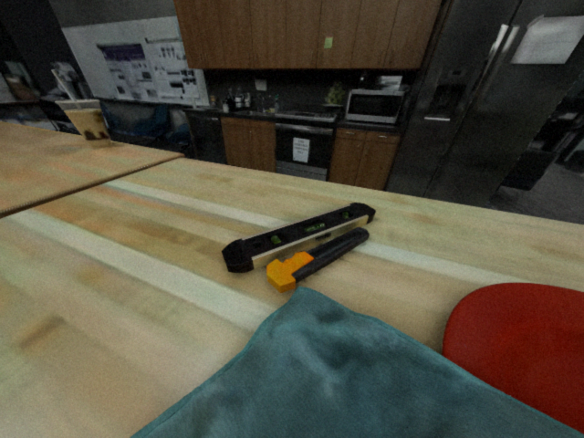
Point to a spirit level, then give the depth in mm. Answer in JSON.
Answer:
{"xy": [239, 251], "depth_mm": 208}

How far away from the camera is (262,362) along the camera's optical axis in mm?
116

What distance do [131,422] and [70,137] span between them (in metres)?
1.044

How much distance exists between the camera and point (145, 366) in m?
0.135

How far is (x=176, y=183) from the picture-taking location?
38.5 centimetres

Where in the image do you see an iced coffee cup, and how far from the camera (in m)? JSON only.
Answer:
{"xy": [92, 116], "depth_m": 0.546}

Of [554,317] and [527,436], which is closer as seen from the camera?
[527,436]

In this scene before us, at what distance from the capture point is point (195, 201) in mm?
329

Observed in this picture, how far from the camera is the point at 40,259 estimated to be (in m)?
0.215

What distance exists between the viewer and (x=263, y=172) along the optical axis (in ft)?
1.447

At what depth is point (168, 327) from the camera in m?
0.157

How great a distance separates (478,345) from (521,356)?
0.041 m

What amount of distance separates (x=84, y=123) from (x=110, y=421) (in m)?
0.769

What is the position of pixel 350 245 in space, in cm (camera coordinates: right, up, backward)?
(7.2, -3.2, -22.7)

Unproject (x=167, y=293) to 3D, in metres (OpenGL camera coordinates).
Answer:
(-0.122, -0.073, -0.182)

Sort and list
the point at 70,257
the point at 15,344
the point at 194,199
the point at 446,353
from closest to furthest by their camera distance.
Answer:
1. the point at 446,353
2. the point at 15,344
3. the point at 70,257
4. the point at 194,199

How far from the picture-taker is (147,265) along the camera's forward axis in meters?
0.210

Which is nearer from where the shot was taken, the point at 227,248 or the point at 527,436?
the point at 527,436

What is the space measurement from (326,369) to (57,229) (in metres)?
0.386
